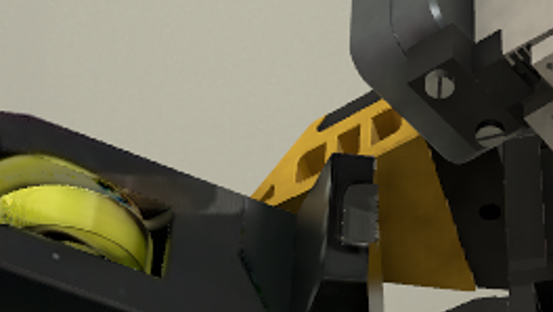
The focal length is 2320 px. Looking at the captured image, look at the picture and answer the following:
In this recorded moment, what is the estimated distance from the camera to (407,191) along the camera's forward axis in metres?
0.580

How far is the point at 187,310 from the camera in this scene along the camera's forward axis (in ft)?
1.777

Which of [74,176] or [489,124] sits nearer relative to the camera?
[489,124]

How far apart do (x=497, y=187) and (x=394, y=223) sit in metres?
0.028

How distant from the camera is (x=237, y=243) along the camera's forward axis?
56.3cm

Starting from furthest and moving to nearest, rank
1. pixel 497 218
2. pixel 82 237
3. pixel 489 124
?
pixel 497 218 → pixel 82 237 → pixel 489 124

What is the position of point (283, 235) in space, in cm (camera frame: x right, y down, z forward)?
(0.2, 2.0, 57.1)

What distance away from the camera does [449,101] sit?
1.598 feet

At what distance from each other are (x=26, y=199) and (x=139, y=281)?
0.033 meters

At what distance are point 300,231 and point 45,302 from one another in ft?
0.230

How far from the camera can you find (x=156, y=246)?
1.875 feet

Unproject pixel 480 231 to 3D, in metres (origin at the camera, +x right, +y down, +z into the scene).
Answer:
(0.052, 0.019, 0.591)

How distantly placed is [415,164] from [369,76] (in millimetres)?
78

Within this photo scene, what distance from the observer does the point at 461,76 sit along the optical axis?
482 mm

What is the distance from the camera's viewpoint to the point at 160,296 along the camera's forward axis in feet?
1.776

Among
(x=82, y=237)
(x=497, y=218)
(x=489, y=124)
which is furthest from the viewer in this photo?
(x=497, y=218)

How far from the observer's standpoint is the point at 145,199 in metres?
0.561

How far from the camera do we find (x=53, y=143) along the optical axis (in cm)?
55.8

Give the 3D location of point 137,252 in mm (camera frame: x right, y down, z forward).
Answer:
(-33, 23, 549)

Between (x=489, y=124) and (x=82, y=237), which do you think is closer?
(x=489, y=124)

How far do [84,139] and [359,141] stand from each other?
0.073 m

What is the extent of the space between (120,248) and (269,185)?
2.45 inches
